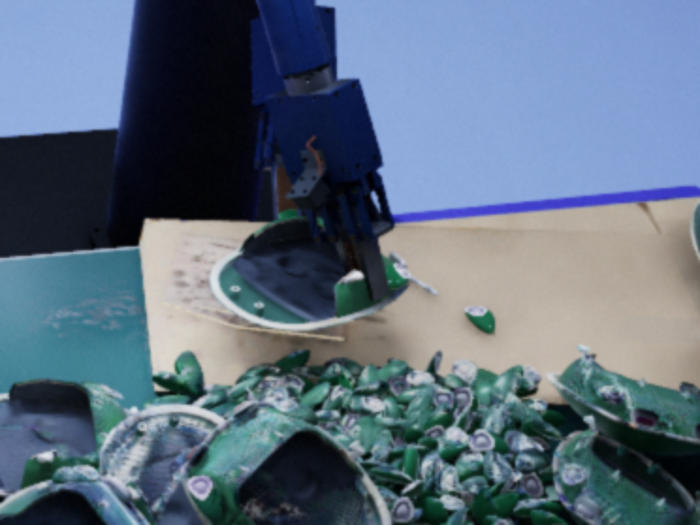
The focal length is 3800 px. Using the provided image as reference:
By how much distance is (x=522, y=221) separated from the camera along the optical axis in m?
3.630

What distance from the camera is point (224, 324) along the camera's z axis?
11.246ft

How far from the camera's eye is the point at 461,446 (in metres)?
3.223

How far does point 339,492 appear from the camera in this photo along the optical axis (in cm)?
312.8

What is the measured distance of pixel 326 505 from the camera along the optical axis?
122.81 inches

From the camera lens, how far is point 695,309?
3.552 meters

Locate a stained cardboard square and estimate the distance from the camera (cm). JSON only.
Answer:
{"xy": [175, 294], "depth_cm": 344.9}

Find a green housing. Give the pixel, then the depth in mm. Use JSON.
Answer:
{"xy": [318, 298], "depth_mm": 3349}

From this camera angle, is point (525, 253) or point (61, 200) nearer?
point (525, 253)

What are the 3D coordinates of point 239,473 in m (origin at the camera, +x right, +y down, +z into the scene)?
(-0.089, 0.171, 3.074)

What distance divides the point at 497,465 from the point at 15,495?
42.9 cm

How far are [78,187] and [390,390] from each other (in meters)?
0.900

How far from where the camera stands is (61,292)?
11.285 feet

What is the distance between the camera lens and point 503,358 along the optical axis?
3447mm

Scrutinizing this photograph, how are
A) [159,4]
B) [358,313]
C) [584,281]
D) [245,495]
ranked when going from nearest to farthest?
[245,495] < [358,313] < [584,281] < [159,4]

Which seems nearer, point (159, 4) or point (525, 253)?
point (525, 253)

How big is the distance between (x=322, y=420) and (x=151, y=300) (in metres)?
0.259

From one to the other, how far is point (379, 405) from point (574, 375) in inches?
6.81

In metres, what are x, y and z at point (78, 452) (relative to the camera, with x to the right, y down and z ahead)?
(-0.230, 0.161, 3.212)
